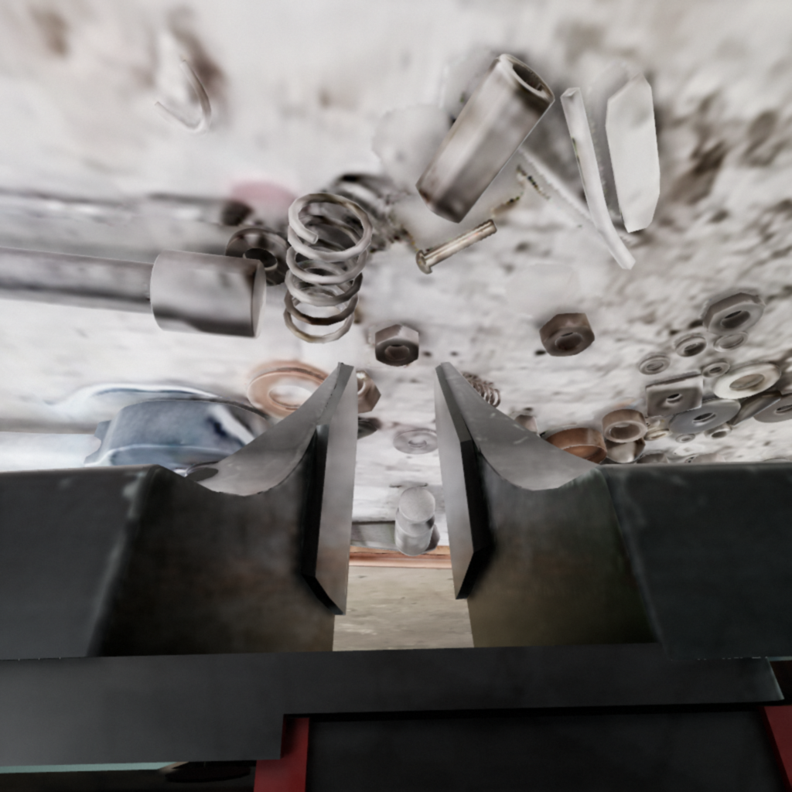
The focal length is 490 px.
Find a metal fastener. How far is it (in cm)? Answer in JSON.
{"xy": [478, 233], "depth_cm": 11.6}
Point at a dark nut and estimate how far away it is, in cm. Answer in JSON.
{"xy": [390, 357], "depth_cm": 15.2}
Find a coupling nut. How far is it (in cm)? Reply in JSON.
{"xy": [468, 143], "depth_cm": 9.0}
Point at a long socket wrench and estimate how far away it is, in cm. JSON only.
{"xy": [222, 312], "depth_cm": 11.1}
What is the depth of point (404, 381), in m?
0.17
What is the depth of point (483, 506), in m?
0.08
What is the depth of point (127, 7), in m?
0.08
